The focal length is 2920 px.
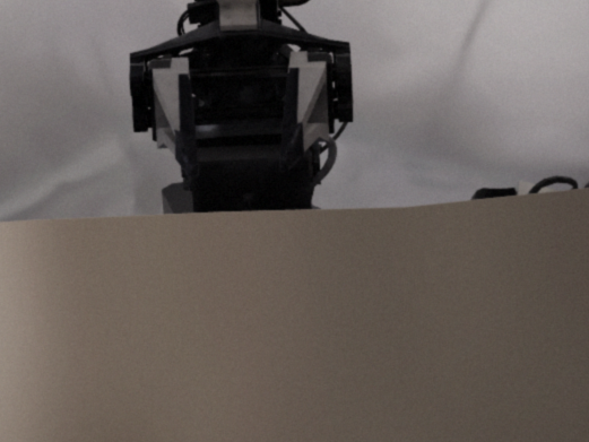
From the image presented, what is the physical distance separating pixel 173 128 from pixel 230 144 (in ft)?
0.956

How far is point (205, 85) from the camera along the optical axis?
193.3 centimetres

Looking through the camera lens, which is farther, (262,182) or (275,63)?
(262,182)

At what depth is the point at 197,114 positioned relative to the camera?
1947mm

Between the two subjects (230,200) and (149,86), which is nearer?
(149,86)

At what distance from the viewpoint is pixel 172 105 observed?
1900mm

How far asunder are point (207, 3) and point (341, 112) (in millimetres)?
121

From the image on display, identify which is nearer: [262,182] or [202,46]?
[202,46]

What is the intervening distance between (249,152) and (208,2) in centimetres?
21.4

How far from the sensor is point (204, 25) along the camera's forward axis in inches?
78.91

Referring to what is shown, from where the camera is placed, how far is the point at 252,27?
6.377 ft

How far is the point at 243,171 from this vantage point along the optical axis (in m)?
2.151

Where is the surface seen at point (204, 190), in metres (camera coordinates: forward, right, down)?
(2.157, -0.067, -0.023)

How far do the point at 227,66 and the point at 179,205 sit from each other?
1.224ft

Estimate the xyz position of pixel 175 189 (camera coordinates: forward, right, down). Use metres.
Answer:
(2.349, -0.095, -0.025)

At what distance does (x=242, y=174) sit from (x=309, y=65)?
0.820ft

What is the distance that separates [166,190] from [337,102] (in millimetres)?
421

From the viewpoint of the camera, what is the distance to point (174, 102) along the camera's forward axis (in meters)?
1.902

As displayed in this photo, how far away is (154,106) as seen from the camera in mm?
1937

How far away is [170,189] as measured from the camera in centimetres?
235.0

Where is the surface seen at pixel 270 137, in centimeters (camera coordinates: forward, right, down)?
(218.1, -1.8, -6.2)
